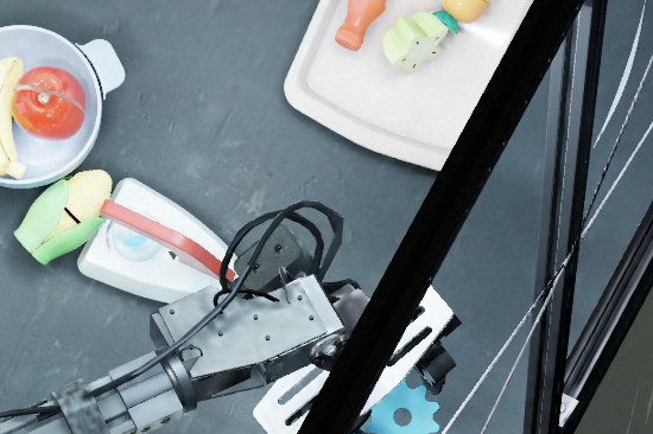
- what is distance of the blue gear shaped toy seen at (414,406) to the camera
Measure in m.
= 3.46
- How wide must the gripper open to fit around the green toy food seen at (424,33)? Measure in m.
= 0.05
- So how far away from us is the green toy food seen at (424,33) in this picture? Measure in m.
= 3.60
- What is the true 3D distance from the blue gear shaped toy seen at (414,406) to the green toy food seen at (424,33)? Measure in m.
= 0.31
